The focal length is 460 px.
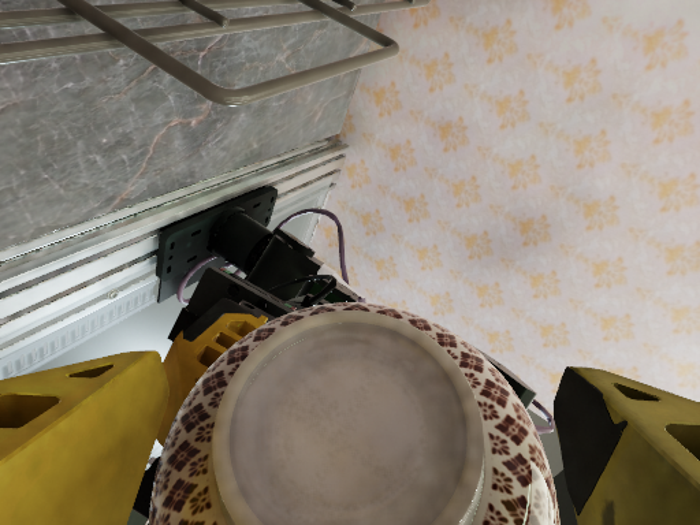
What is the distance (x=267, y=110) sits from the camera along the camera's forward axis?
54.4 cm

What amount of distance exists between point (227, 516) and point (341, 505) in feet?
0.074

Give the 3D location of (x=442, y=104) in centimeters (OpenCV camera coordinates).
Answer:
(14.3, -24.5, 71.8)

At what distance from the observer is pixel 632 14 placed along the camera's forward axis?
567 mm

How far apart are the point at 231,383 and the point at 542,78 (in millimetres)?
677

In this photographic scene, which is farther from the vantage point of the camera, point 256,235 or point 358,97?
point 358,97

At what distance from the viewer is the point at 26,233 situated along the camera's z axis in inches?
14.20

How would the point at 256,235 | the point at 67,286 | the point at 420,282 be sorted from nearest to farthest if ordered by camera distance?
the point at 67,286 < the point at 256,235 < the point at 420,282

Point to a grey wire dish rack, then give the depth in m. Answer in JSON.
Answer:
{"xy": [73, 10], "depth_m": 0.162}

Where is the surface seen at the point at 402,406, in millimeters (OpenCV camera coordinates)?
(11, 31, 98)

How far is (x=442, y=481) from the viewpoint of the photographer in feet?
0.282

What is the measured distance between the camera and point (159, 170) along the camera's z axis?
0.447 metres

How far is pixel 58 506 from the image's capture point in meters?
0.067

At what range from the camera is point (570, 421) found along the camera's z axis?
8.7cm

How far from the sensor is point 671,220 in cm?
63.0

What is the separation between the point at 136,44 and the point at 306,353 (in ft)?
0.400

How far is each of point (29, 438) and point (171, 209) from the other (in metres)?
0.483

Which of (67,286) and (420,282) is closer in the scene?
(67,286)
